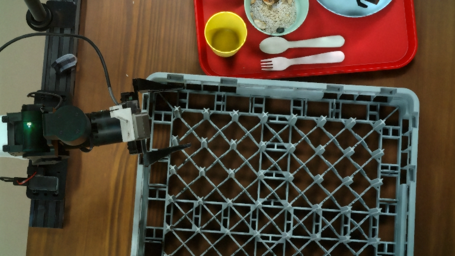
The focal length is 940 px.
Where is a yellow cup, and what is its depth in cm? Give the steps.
Location: (230, 32)
Edges: (210, 17), (240, 47)
Apparent size = √((240 − 210)² + (47 − 17)²) = 42 px
Actual size ≈ 7.7 cm
Distance = focal length × actual size ÷ apparent size = 940 × 7.7 ÷ 42 = 172.3 cm
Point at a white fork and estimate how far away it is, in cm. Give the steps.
Location: (332, 56)
Edges: (273, 64), (344, 57)
Apparent size = √((344 − 273)² + (64 − 57)²) = 71 px
Actual size ≈ 13.5 cm
Distance = focal length × actual size ÷ apparent size = 940 × 13.5 ÷ 71 = 178.7 cm
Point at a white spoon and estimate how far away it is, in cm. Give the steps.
Location: (332, 41)
Edges: (259, 45), (343, 43)
Apparent size = √((343 − 259)² + (45 − 43)²) = 84 px
Actual size ≈ 15.8 cm
Distance = focal length × actual size ÷ apparent size = 940 × 15.8 ÷ 84 = 176.8 cm
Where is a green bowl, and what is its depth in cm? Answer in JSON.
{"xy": [303, 12], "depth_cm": 176.0}
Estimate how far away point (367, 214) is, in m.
1.74
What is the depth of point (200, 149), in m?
1.73
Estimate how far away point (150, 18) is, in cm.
178.4
